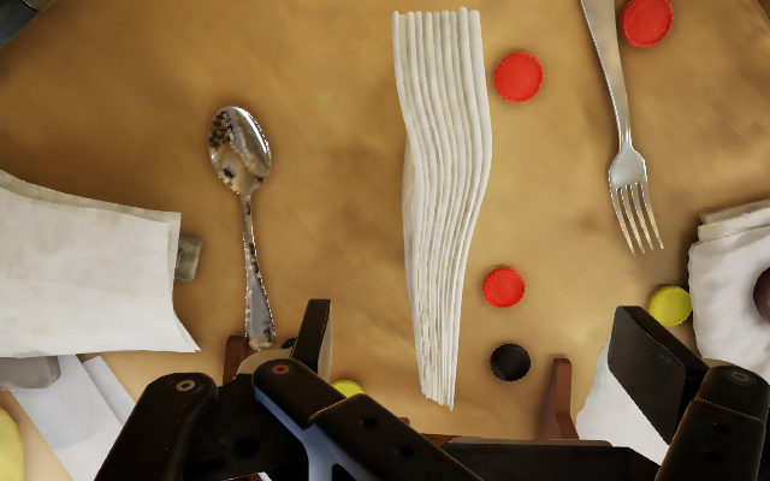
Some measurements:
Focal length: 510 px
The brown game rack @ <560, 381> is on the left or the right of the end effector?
right
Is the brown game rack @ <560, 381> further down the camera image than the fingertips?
yes
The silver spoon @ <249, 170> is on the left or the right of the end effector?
left
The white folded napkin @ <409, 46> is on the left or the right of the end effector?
left
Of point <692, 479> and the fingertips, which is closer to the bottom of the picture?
point <692, 479>
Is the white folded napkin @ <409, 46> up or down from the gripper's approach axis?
up
